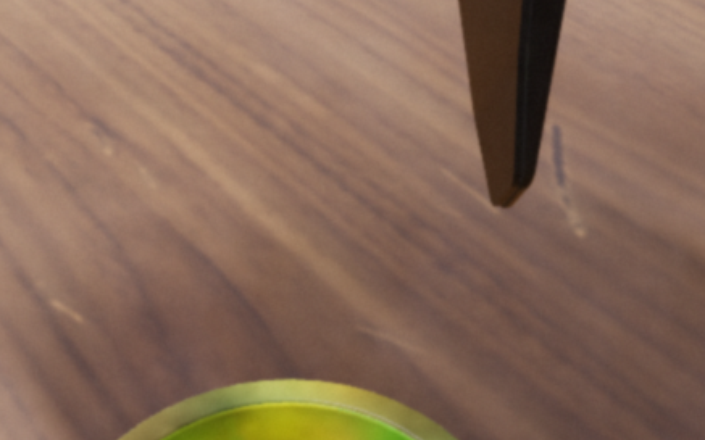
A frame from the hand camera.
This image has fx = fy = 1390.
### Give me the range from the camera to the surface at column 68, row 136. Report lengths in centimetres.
30.1

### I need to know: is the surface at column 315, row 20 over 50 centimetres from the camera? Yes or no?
no

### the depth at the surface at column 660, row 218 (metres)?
0.280

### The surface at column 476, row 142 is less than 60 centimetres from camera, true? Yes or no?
yes

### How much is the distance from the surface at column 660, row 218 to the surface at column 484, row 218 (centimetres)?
3.5

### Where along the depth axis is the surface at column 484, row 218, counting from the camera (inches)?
11.0

